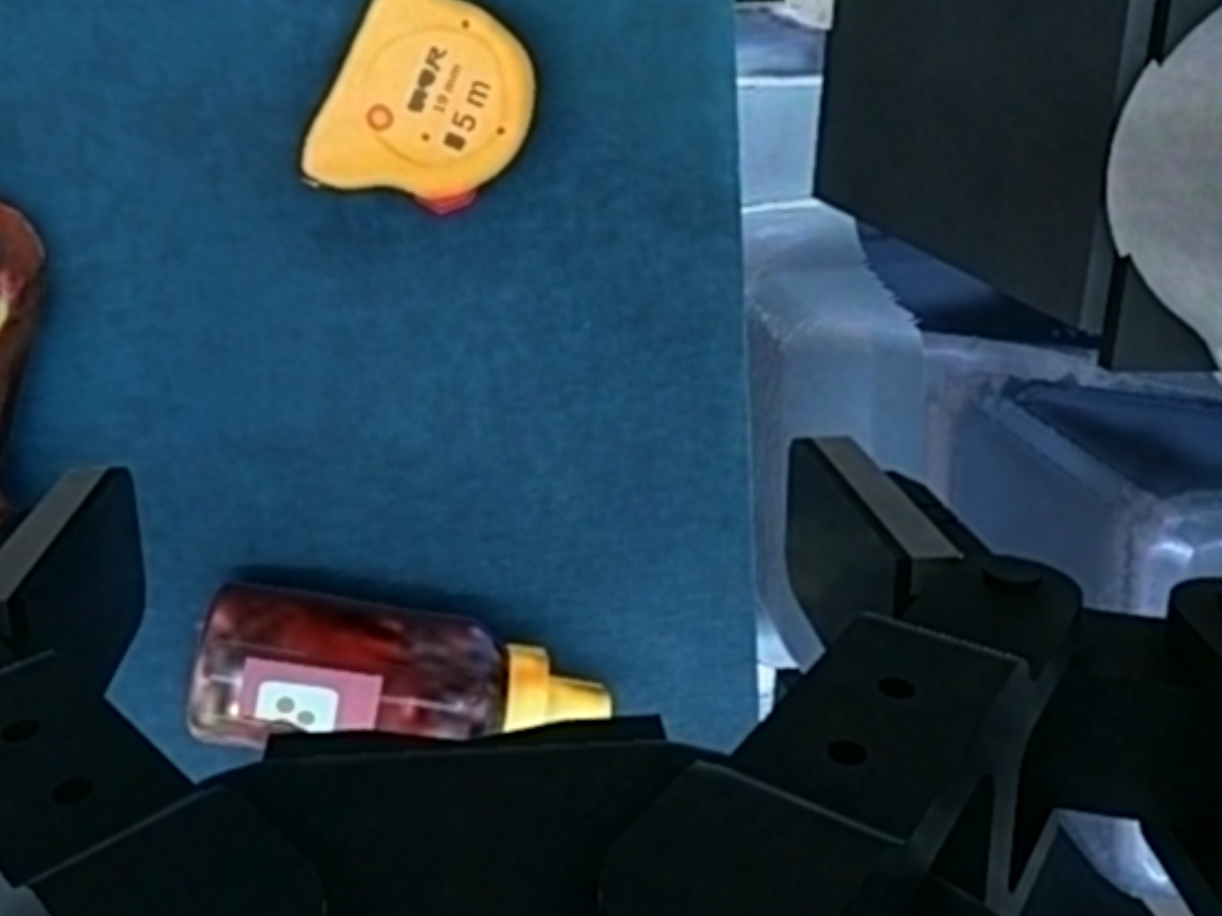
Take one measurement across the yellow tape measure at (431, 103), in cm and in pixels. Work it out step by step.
True size ≈ 6.7 cm
Edge pixels: (392, 184), (478, 9)
Apparent size = √((478 − 392)² + (184 − 9)²) = 195 px
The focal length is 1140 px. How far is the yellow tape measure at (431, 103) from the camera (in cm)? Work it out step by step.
Depth = focal length × true size ÷ apparent size = 1140 × 6.7 ÷ 195 = 39.2 cm
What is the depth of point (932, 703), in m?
0.079
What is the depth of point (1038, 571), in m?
0.103
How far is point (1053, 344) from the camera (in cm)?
58.8
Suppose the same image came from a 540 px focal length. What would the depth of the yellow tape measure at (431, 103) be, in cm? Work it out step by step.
Depth = focal length × true size ÷ apparent size = 540 × 6.7 ÷ 195 = 18.6 cm
